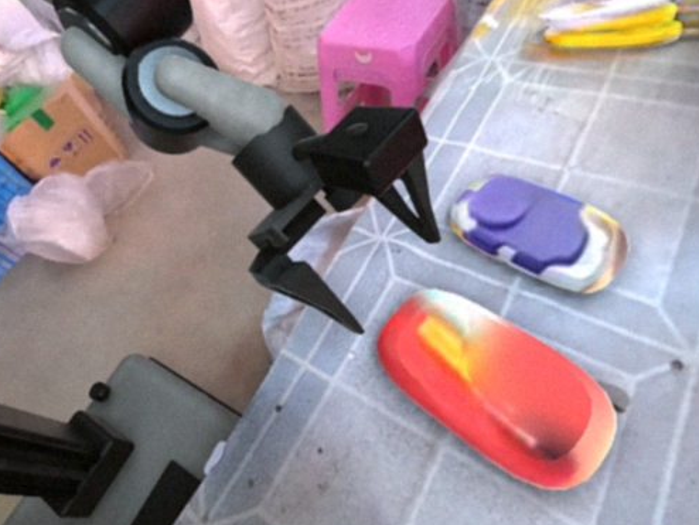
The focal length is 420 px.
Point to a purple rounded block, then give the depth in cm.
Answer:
[536, 237], 35.7 cm

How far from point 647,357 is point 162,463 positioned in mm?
859

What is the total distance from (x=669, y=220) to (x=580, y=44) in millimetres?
236

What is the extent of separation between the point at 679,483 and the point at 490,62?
0.43 metres

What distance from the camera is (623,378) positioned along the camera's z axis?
1.075 feet

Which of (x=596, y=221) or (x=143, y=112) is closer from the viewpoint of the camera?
(x=143, y=112)

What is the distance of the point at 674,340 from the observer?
0.34m

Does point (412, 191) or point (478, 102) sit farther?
point (478, 102)

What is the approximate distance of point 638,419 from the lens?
0.31 meters

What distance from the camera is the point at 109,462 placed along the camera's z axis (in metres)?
0.80

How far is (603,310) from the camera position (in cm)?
35.3

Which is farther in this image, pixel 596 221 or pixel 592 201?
pixel 592 201

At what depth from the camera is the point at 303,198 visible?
9.89 inches

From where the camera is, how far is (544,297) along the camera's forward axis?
363 millimetres

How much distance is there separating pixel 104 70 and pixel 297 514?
0.32 metres

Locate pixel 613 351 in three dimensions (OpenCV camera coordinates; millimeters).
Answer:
(182, 62, 337)

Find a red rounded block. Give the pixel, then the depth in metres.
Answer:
[563,443], 0.284 metres

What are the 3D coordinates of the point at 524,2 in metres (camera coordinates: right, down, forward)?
(0.213, -0.335, 0.564)

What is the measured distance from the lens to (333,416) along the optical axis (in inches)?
13.06
